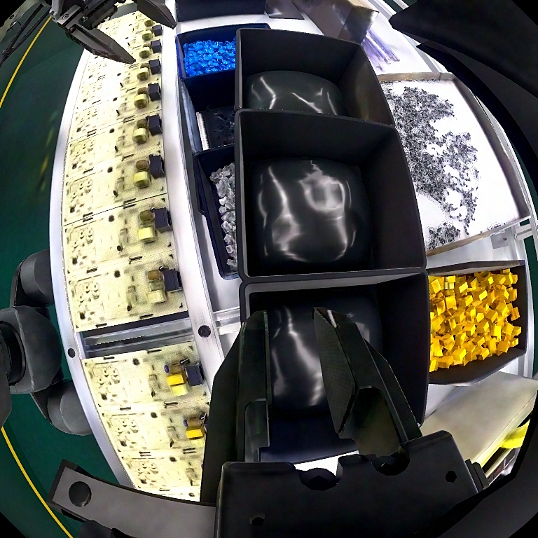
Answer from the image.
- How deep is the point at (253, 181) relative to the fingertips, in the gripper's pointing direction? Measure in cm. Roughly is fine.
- 11 centimetres along the approach axis.
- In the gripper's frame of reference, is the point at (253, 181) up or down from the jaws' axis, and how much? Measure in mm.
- The gripper's vertical error to the point at (253, 181), expressed in its own frame, is 45 millimetres up.
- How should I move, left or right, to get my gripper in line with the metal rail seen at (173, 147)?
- I'd say left.
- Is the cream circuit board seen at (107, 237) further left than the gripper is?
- Yes
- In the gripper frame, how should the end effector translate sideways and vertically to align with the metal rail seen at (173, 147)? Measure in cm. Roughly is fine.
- In the tool frame, pointing the fingers straight at the metal rail seen at (173, 147) calls for a shift of 12 centimetres to the left and 8 centimetres up.
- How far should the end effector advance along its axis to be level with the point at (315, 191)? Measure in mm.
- Approximately 98 millimetres.
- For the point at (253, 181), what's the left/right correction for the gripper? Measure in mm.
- For the point at (253, 181): 19 millimetres to the left.
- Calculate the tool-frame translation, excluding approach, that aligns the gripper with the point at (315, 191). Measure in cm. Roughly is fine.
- Aligning the claw with the point at (315, 191) in the gripper frame takes 3 centimetres to the right and 4 centimetres up.
